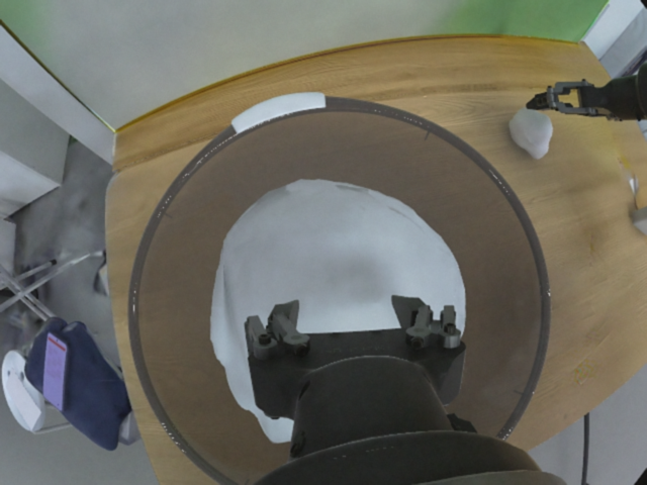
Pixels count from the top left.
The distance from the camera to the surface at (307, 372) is 0.100 m.
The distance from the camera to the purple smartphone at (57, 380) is 0.386 m.
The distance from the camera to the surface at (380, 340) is 0.128 m.
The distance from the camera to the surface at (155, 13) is 0.272 m.
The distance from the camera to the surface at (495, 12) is 0.404 m.
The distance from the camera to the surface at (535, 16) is 0.407 m.
